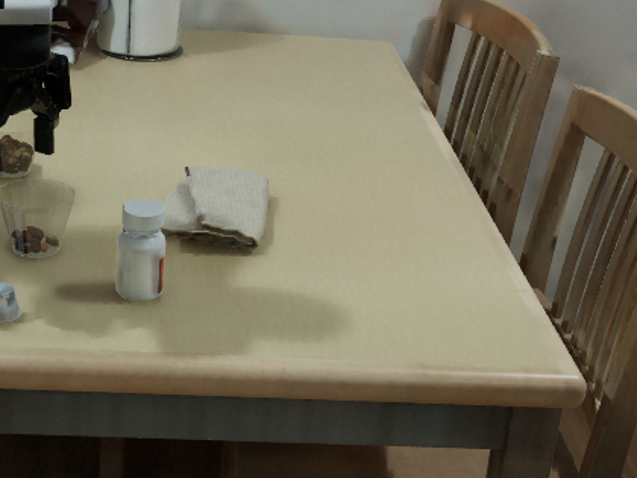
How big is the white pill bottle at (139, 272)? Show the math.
Actual size ≈ 7.6 cm
Opposite edges: (139, 300), (141, 230)
Size in pixels = √((141 - 139)² + (300 - 230)²) = 70 px
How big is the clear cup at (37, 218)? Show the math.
Actual size ≈ 7.0 cm
Opposite edges: (3, 218), (67, 218)
Size in pixels = 67 - 3 = 64 px
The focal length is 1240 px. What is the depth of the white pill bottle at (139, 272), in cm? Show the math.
Depth = focal length × actual size / size in pixels = 1240 × 7.6 / 70 = 134.6 cm
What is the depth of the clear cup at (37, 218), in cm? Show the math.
Depth = focal length × actual size / size in pixels = 1240 × 7.0 / 64 = 135.6 cm
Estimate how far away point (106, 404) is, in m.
1.235
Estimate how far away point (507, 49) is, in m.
2.195
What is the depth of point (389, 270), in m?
1.420
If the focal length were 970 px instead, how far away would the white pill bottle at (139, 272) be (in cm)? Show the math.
Depth = focal length × actual size / size in pixels = 970 × 7.6 / 70 = 105.3 cm
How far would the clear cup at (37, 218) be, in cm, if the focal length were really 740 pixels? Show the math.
Depth = focal length × actual size / size in pixels = 740 × 7.0 / 64 = 80.9 cm
